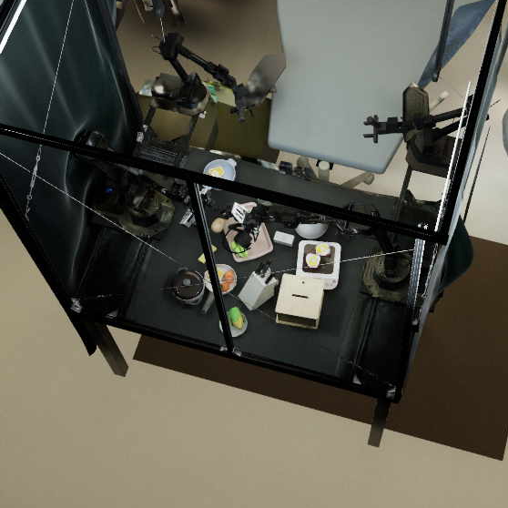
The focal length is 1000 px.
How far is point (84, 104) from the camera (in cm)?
325.7
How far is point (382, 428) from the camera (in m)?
3.852
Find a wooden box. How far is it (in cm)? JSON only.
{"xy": [303, 292], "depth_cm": 348.0}
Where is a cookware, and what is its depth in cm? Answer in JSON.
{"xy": [180, 293], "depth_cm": 353.2}
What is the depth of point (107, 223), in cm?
368.7
